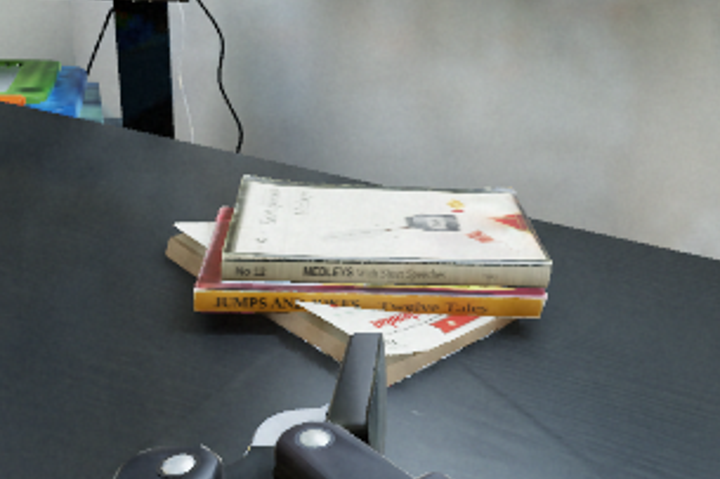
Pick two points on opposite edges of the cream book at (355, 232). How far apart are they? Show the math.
Actual span ≈ 17.6 cm
Edge pixels: (229, 227), (540, 241)
Span in pixels = √((540 − 229)² + (241 − 227)²) = 311 px
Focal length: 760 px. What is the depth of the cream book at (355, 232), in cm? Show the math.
Depth = focal length × actual span / span in pixels = 760 × 17.6 / 311 = 43.0 cm
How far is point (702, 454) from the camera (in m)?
0.342
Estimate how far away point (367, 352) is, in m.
0.143
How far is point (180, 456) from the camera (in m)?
0.107
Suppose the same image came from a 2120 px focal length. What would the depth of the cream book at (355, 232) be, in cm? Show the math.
Depth = focal length × actual span / span in pixels = 2120 × 17.6 / 311 = 120.0 cm
